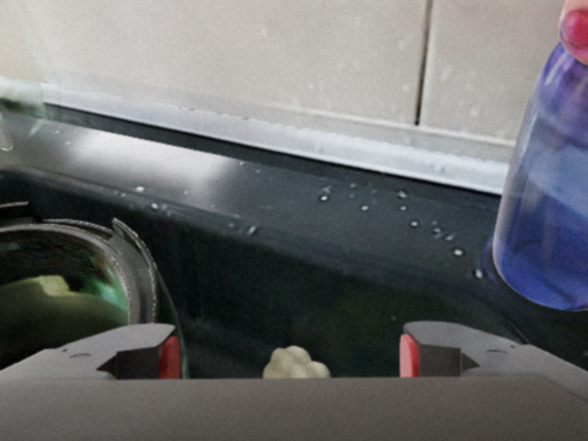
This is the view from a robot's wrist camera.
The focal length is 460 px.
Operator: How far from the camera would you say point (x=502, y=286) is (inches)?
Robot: 10.9 in.
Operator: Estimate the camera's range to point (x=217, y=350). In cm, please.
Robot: 38.6 cm.
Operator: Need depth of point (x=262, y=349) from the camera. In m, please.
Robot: 0.375 m.
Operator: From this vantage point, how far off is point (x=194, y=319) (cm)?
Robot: 39.8 cm.
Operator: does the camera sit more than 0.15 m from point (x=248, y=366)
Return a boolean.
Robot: True
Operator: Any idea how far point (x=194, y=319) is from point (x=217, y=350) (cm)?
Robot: 3.4 cm.
